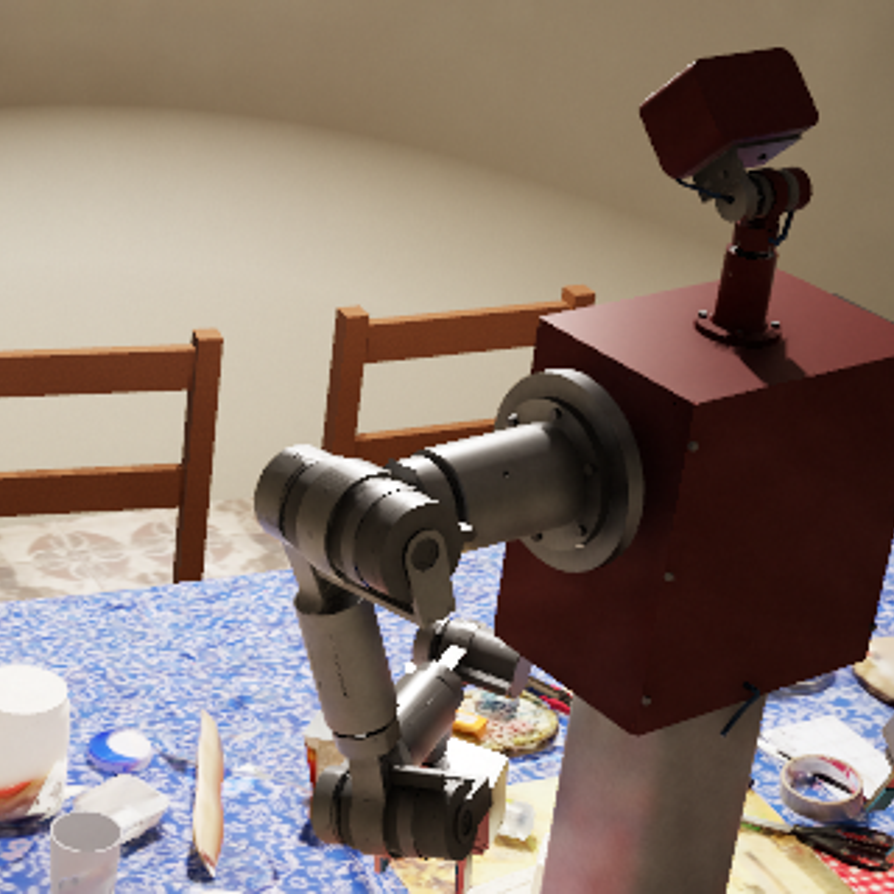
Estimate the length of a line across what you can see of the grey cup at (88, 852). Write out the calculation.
Real size ≈ 6.7 cm
Edge pixels: (50, 852), (119, 852)
Apparent size = 119 − 50 = 69 px
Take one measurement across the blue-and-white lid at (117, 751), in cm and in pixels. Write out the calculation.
Real size ≈ 7.1 cm
Edge pixels: (86, 751), (150, 751)
Apparent size = 150 − 86 = 64 px
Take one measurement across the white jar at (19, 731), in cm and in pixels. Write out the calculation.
Real size ≈ 16.7 cm
Edge pixels: (19, 664), (19, 824)
Apparent size = 824 − 664 = 160 px
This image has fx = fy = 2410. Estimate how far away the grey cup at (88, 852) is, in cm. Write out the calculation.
Distance from the camera = focal length × real size ÷ apparent size = 2410 × 6.7 ÷ 69 = 234.0 cm
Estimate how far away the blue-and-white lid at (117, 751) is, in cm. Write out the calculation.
Distance from the camera = focal length × real size ÷ apparent size = 2410 × 7.1 ÷ 64 = 267.4 cm
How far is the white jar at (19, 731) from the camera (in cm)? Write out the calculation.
Distance from the camera = focal length × real size ÷ apparent size = 2410 × 16.7 ÷ 160 = 251.5 cm
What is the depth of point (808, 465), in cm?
185.7
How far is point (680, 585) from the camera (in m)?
1.83
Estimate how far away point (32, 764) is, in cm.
250.2
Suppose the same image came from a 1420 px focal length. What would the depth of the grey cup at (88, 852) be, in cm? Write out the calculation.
Distance from the camera = focal length × real size ÷ apparent size = 1420 × 6.7 ÷ 69 = 137.9 cm
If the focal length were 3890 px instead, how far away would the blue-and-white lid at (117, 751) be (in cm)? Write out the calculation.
Distance from the camera = focal length × real size ÷ apparent size = 3890 × 7.1 ÷ 64 = 431.5 cm
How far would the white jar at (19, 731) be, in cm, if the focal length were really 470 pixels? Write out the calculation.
Distance from the camera = focal length × real size ÷ apparent size = 470 × 16.7 ÷ 160 = 49.1 cm
